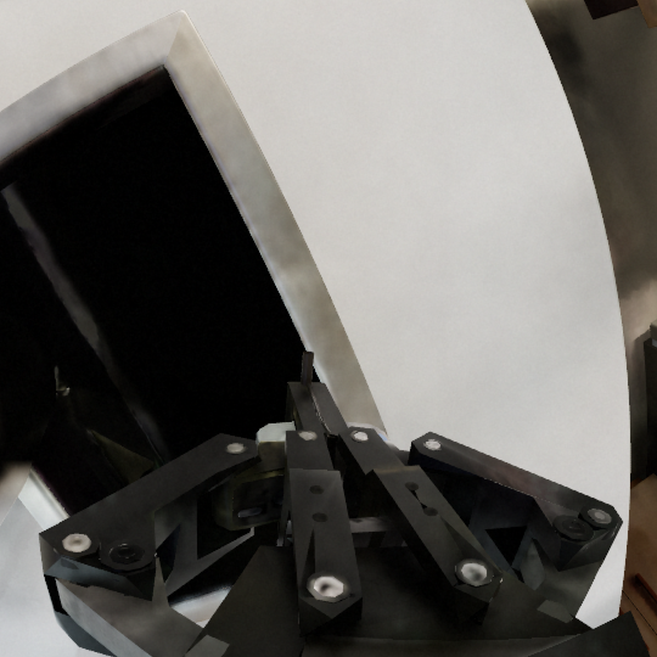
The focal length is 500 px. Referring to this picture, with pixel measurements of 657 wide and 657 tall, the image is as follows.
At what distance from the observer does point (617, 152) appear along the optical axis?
117.9 cm

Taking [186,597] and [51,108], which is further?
[186,597]

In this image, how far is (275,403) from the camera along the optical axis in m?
0.553

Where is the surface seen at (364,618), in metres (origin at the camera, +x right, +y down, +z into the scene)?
(0.008, 0.046, 0.071)

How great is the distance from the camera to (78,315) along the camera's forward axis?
38.8 cm

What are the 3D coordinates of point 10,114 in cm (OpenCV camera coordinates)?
(-12.7, -9.2, 16.3)

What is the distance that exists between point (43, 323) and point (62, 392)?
0.077 metres

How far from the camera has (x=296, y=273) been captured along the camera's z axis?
0.208m

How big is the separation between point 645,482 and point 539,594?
1.780 meters

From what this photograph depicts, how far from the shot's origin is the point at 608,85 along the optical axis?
112.3 centimetres

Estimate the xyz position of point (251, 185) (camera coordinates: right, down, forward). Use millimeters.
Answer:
(-30, -58, 194)

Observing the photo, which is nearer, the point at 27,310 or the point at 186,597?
the point at 186,597

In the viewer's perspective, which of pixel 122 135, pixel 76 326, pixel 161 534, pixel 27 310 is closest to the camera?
pixel 161 534

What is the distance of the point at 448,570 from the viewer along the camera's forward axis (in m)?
0.075

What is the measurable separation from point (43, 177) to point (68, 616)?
46.5cm

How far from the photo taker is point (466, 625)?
7.1cm

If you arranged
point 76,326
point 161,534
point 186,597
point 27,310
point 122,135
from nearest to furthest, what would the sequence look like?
point 161,534 → point 186,597 → point 27,310 → point 76,326 → point 122,135

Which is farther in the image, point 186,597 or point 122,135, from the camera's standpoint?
point 122,135

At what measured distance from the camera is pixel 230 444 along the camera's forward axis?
0.379 feet

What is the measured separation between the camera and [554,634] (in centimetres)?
7.1

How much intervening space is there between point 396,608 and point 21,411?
151 mm

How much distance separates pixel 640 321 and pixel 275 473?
5.175 feet

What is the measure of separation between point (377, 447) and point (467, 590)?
0.054 meters
